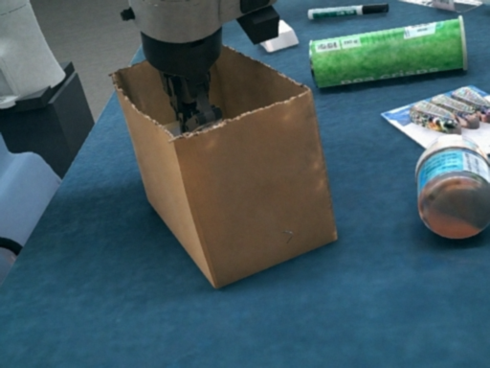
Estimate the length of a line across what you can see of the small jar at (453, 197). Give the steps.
Actual size ≈ 8.0 cm
Edge pixels: (453, 148), (453, 238)
Apparent size = 238 - 148 = 90 px
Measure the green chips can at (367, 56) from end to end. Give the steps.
Actual size ≈ 19.7 cm
Edge pixels: (310, 65), (462, 43)
Apparent size = √((462 - 310)² + (65 - 43)²) = 154 px
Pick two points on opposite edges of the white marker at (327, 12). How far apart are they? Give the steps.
Actual size ≈ 9.7 cm
Edge pixels: (308, 14), (361, 10)
Apparent size = √((361 - 308)² + (14 - 10)²) = 53 px
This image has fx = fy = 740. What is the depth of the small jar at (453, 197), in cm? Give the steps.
Depth = focal length · actual size / apparent size = 740 · 8.0 / 90 = 65.8 cm
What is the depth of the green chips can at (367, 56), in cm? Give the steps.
Depth = focal length · actual size / apparent size = 740 · 19.7 / 154 = 94.7 cm
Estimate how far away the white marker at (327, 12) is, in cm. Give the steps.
Depth = focal length · actual size / apparent size = 740 · 9.7 / 53 = 135.4 cm
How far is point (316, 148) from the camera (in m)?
0.65
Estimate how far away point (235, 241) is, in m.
0.66
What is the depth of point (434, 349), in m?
0.55
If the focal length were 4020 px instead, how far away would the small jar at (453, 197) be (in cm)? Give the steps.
Depth = focal length · actual size / apparent size = 4020 · 8.0 / 90 = 357.3 cm
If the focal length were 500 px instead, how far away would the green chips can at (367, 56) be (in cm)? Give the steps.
Depth = focal length · actual size / apparent size = 500 · 19.7 / 154 = 64.0 cm
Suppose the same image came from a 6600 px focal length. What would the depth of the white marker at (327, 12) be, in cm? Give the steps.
Depth = focal length · actual size / apparent size = 6600 · 9.7 / 53 = 1207.9 cm
